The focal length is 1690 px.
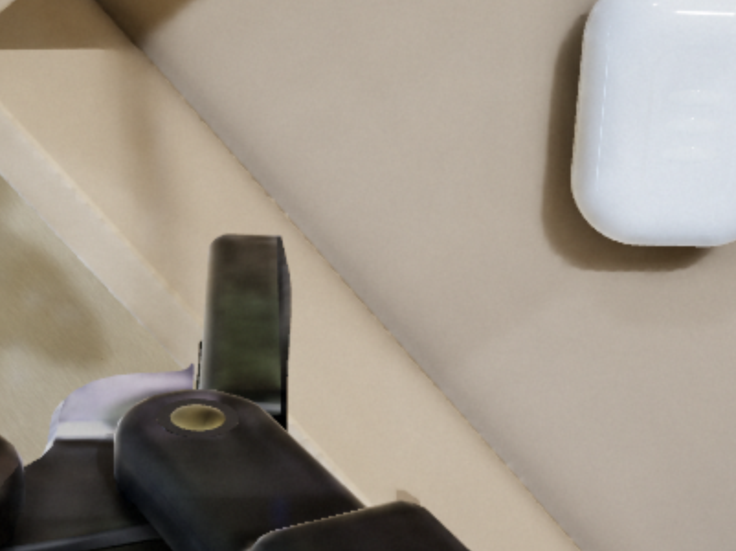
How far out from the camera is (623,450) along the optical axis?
39.4cm

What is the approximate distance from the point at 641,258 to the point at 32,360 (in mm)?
256

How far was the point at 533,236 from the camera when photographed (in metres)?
0.373

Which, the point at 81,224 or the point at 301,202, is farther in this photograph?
the point at 301,202

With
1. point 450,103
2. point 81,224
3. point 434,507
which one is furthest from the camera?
point 450,103

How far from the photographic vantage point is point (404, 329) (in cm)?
38.0

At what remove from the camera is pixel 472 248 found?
1.225ft

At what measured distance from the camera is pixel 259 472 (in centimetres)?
11.7

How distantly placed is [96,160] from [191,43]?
7.5 cm

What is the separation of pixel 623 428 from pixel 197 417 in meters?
0.280

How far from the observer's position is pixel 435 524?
105 mm

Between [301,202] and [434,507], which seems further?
[301,202]

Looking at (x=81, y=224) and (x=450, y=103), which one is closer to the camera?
(x=81, y=224)

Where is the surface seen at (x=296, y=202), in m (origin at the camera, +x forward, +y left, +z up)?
(0.368, 0.016, 0.016)

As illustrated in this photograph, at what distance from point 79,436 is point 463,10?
0.768ft

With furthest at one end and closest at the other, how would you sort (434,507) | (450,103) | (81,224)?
1. (450,103)
2. (434,507)
3. (81,224)

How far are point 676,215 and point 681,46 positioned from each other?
0.036 meters

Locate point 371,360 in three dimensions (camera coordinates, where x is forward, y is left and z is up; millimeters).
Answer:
(353, -1, -18)

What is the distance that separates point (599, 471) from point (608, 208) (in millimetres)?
77

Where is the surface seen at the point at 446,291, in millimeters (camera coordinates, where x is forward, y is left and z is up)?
(377, -18, -3)

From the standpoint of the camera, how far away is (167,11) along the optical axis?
13.80 inches

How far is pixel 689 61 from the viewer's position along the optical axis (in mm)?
336

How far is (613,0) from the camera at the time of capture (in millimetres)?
337
